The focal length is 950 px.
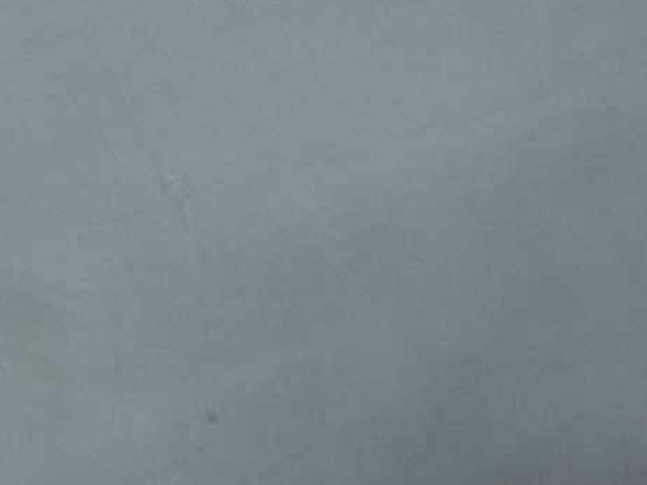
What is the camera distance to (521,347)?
0.20 metres

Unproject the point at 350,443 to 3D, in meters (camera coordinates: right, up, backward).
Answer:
(0.006, -0.041, -0.191)

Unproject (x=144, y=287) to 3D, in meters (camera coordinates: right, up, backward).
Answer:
(-0.039, -0.010, -0.213)

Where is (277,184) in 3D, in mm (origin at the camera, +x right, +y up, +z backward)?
(-11, 13, -224)

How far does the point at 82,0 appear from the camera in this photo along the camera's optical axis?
0.26m

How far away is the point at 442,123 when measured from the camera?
23.0 centimetres

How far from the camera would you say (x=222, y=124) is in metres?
0.23

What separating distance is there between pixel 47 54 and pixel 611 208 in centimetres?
14.5

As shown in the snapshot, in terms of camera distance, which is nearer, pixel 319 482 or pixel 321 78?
pixel 319 482

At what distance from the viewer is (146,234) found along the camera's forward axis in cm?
22.0

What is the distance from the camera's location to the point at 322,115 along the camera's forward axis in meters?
0.23

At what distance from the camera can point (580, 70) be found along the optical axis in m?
0.24

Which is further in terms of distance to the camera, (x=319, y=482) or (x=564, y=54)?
(x=564, y=54)

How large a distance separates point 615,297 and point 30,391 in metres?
0.13

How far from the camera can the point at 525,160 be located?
223mm

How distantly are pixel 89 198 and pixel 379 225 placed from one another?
6.8 centimetres

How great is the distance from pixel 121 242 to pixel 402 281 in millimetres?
64

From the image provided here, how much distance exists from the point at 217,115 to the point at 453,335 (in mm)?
81

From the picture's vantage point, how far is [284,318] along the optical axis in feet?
0.68

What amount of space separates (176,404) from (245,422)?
0.050ft
